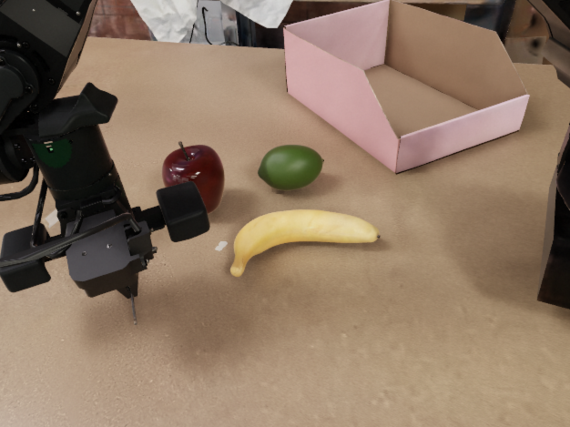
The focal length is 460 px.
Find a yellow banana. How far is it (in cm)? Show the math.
Pixel: (294, 228)
Edge pixels: (234, 250), (359, 217)
Size in pixels = sqrt((359 - 234)^2 + (250 - 217)^2) = 129 px
True size ≈ 13.8 cm
Depth = focal length * true size / size in pixels = 460 * 13.8 / 129 = 49.2 cm
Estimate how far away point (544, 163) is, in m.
0.583
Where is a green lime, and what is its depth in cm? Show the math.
Pixel: (297, 160)
Edge pixels: (258, 167), (322, 167)
Size in pixels = 322 - 258 = 64 px
True size ≈ 7.9 cm
Depth = focal length * true size / size in pixels = 460 * 7.9 / 64 = 56.8 cm
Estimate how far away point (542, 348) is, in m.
0.388
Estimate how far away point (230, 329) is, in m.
0.442
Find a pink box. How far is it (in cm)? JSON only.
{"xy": [385, 60], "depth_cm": 86.3}
